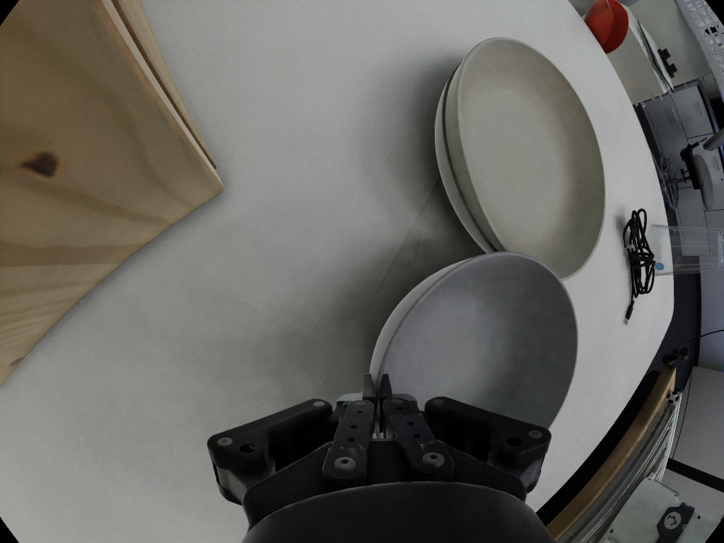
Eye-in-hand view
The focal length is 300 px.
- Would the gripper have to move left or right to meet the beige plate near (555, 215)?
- Right, judging by the image.
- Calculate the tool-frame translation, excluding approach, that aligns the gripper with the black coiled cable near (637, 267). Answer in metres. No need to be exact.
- Move the gripper 0.39 metres to the right and 0.07 metres up.
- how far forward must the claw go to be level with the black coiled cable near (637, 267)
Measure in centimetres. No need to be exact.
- Looks like 13 centimetres.
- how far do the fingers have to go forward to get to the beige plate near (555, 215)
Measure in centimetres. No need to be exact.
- Still 9 centimetres.
